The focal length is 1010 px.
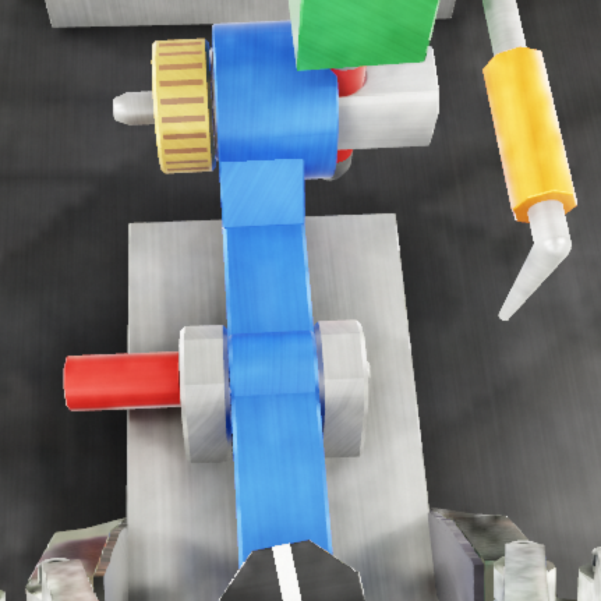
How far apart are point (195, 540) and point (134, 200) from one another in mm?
108

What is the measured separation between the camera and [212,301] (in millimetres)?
232

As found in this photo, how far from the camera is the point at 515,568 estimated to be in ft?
0.473

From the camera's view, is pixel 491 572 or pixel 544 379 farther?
pixel 544 379

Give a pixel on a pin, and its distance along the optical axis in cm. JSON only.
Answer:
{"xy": [137, 382], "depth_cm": 20.6}

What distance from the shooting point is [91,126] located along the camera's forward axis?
0.288m

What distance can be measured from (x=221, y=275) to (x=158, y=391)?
0.039 meters

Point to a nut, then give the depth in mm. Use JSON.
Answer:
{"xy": [170, 94], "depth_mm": 208}

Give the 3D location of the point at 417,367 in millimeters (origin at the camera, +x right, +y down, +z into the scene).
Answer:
(30, 17, 259)

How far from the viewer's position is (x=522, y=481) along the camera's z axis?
247 mm

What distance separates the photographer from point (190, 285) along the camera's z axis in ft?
0.766

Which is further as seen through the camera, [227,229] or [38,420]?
[38,420]

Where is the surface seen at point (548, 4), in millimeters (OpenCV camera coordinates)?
(75, -89, 314)

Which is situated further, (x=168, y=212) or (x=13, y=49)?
(x=13, y=49)

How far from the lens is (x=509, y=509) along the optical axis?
0.244 m

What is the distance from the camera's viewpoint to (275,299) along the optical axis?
21.3 cm

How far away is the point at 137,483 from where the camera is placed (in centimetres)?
21.2

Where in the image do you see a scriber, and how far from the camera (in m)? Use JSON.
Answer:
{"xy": [520, 92], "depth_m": 0.154}

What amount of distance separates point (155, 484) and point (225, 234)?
0.056m

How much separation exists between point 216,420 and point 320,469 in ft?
0.079
